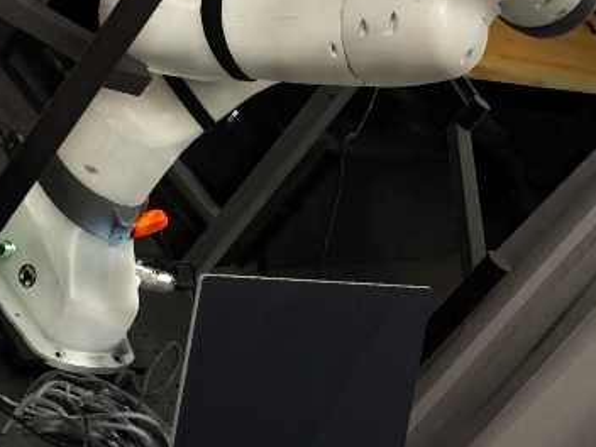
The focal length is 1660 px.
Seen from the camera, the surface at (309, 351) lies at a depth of 4.7 feet.
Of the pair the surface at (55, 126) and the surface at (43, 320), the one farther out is the surface at (43, 320).
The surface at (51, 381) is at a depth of 5.3 feet.
